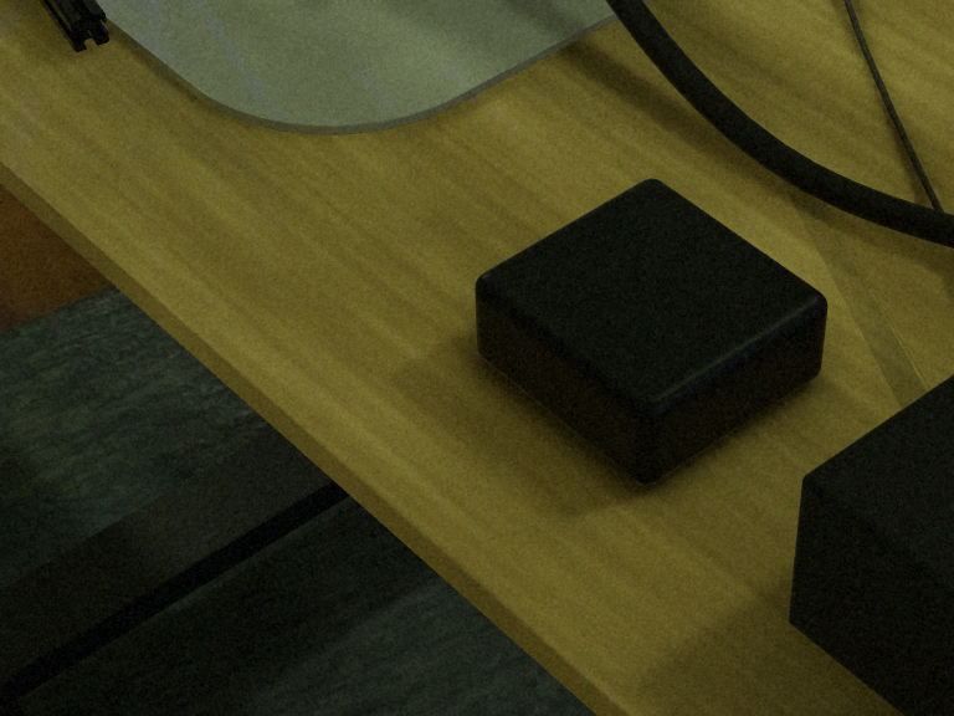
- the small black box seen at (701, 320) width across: 12.8 cm
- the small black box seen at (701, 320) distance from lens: 110.2 cm
